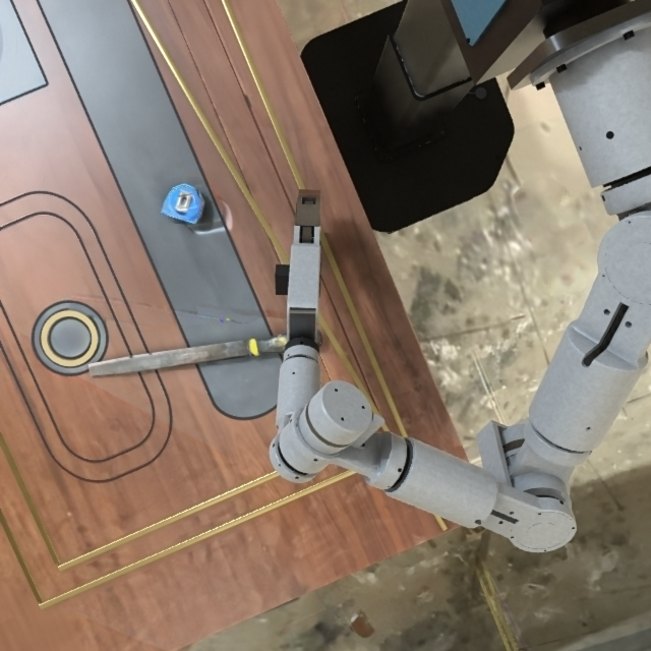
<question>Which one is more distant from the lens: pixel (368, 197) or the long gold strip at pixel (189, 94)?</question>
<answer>pixel (368, 197)</answer>
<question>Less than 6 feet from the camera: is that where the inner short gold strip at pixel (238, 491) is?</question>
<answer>yes</answer>
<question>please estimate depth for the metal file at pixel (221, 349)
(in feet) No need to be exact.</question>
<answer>4</answer>
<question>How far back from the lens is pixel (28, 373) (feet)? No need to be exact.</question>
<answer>4</answer>
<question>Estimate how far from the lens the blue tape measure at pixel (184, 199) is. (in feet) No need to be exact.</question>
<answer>4</answer>
